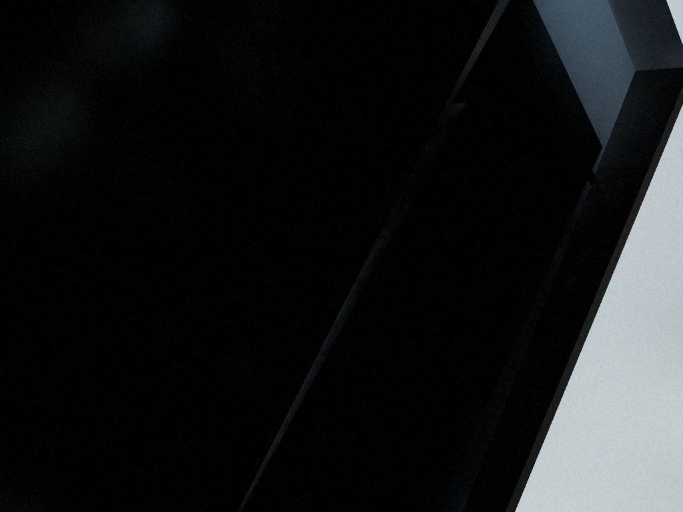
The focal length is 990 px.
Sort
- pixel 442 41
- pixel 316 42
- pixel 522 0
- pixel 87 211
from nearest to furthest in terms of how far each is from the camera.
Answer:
pixel 87 211, pixel 316 42, pixel 442 41, pixel 522 0

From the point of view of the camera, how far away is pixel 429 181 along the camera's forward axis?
9.090ft

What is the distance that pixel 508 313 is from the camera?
10.546 feet

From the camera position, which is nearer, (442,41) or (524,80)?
(442,41)

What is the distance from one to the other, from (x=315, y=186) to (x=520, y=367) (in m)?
1.201

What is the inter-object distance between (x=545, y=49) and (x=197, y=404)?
5.947 feet

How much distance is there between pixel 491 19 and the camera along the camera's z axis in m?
3.086

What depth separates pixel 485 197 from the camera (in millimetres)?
3076

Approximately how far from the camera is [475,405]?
121.70 inches

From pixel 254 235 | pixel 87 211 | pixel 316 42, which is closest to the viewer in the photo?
pixel 87 211

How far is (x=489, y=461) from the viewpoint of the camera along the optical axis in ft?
10.247

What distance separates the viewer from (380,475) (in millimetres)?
2712

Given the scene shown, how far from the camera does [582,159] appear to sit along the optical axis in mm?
3534

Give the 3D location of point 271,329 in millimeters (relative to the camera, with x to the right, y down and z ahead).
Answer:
(-166, 173, 2354)

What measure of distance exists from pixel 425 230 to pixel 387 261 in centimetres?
25.1

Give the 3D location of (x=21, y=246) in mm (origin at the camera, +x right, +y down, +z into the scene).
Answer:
(-589, -18, 1820)

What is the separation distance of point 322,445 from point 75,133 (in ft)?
3.436

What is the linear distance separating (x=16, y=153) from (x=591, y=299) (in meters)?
2.125

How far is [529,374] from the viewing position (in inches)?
128.56

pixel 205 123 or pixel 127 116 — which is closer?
pixel 127 116

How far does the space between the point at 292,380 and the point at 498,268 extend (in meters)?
0.999

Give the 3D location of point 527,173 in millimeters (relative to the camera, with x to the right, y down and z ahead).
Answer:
(610, -271, 3256)

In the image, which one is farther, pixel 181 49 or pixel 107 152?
pixel 181 49
